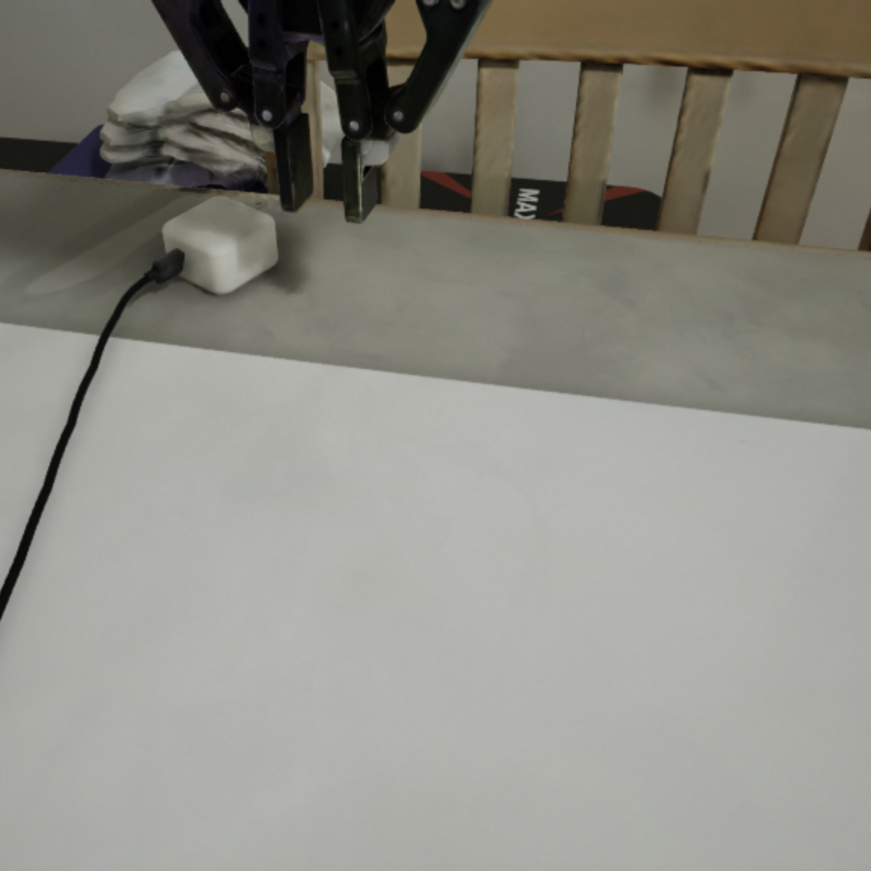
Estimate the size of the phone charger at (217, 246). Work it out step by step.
Physical size ≈ 5.2 cm
Edges: (183, 265), (272, 217)
Apparent size = √((272 − 183)² + (265 − 217)²) = 101 px
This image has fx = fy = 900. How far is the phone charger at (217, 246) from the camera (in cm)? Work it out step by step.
Distance from the camera = focal length × physical size / apparent size = 900 × 5.2 / 101 = 46.3 cm
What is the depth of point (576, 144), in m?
0.577
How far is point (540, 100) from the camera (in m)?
1.292
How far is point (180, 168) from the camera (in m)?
1.121
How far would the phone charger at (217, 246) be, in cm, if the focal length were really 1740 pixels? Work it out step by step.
Distance from the camera = focal length × physical size / apparent size = 1740 × 5.2 / 101 = 89.6 cm
